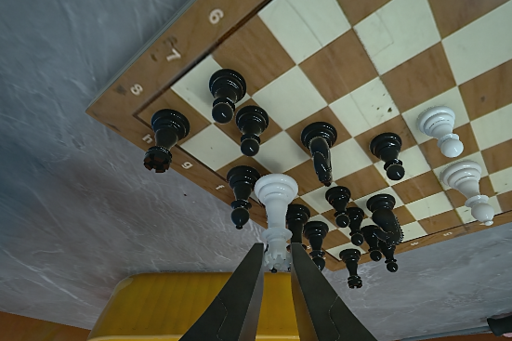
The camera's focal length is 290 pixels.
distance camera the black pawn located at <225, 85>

About 119 millimeters

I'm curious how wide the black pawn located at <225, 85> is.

About 13 millimeters

